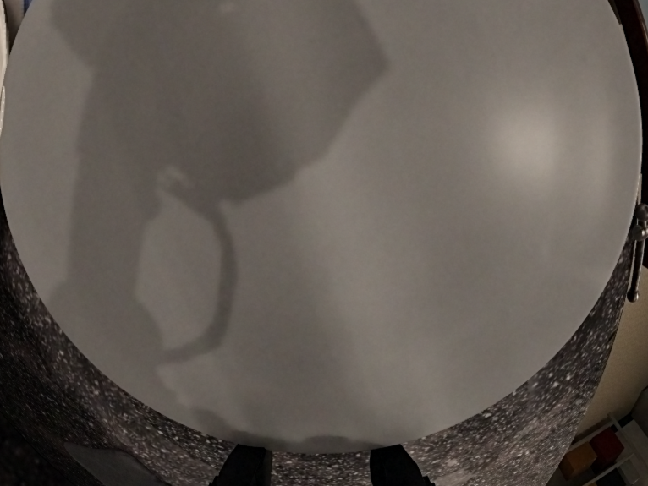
With respect to the fingers, the spot at pixel column 457, row 476 is located on the right.
To face the spot at pixel column 315, row 482 head-on, the hand should translate 0.4 cm to the left and 5.5 cm down.
In the wrist view, the vertical jog that puts the tool tip in line with the spot at pixel column 457, row 476 is 6.8 cm down.
Depth-wise, along the approach, the spot at pixel column 315, row 482 lies in front of the fingers by 2.7 cm.
Counting only the direction the gripper points, the spot at pixel column 457, row 476 is ahead of the jaw tips by 3.0 cm.
